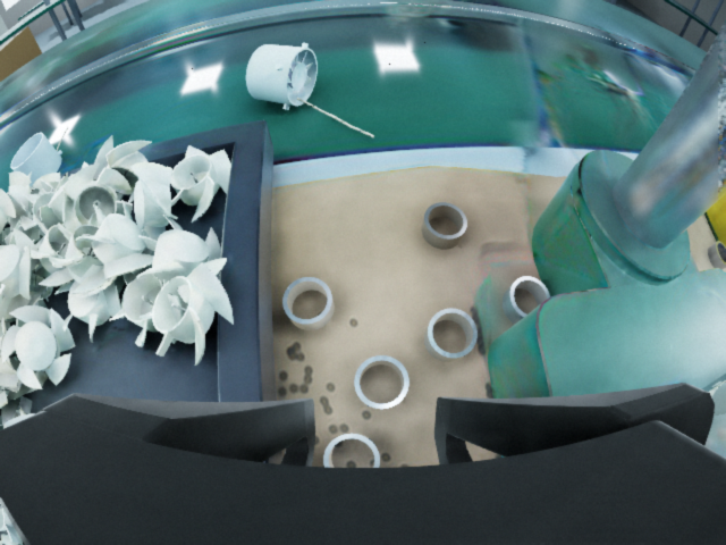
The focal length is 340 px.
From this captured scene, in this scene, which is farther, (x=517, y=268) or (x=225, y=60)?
(x=225, y=60)

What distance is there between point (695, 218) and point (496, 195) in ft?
0.40

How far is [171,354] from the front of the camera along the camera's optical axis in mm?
138

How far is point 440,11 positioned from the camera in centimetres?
36.9

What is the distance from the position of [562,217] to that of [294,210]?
0.479 ft

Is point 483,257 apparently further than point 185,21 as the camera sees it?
No

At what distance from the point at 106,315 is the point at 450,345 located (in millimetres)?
178

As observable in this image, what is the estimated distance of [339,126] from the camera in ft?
0.81

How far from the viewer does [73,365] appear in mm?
132

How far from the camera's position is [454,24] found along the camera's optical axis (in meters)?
0.36

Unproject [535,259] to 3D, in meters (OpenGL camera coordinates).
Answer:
(0.098, 0.007, -0.174)

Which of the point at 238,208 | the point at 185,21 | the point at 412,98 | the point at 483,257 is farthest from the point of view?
the point at 185,21

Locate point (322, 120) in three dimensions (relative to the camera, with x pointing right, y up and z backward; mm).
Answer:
(-32, 121, -251)

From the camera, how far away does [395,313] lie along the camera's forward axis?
164 millimetres

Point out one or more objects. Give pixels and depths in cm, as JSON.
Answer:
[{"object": "white impeller", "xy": [93, 228], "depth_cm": 13.7}, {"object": "silver ring", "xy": [362, 368], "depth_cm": 14.2}]

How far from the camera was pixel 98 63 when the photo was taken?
33.0 cm

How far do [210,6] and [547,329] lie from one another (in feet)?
2.00

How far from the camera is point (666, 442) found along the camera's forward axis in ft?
0.06
